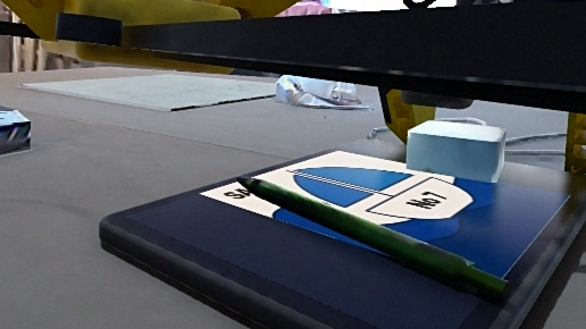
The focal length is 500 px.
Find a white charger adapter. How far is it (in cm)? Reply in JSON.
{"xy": [436, 137], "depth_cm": 30.0}
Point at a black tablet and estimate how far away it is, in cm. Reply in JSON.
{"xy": [240, 263], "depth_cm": 18.2}
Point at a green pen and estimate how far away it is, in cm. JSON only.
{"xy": [377, 238], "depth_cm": 19.1}
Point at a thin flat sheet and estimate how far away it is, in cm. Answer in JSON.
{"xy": [145, 92], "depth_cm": 75.2}
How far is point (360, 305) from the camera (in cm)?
15.4
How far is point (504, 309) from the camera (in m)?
0.15
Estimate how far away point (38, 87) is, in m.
0.81
